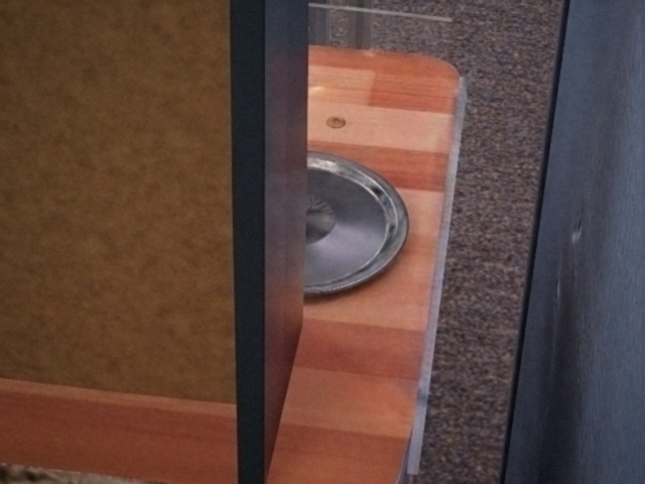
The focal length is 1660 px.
### Is the spot at pixel (114, 189) at less than 100 cm from the camera?
A) No
B) Yes
B)

### Is the spot at pixel (459, 290) at less than 60 cm from the camera?
A) No
B) Yes
A)

### Is the spot at pixel (190, 477) at less than 40 cm from the camera?
A) No
B) Yes
A)

### Is the spot at pixel (370, 447) at less than 40 cm from the camera?
A) Yes
B) No
B)

### Is the spot at pixel (65, 6) at less than 90 cm from the camera?
A) No
B) Yes
B)

### Is the spot at pixel (121, 228) at less than 110 cm from the camera?
A) Yes
B) No
A)

### What's the camera depth reading for the spot at pixel (350, 146)?
A) 34 cm
B) 16 cm
C) 74 cm
D) 161 cm
C)

### What distance separates the spot at pixel (121, 228) from the spot at pixel (190, 477)?
A) 9 cm
B) 5 cm
C) 18 cm
D) 33 cm
A)

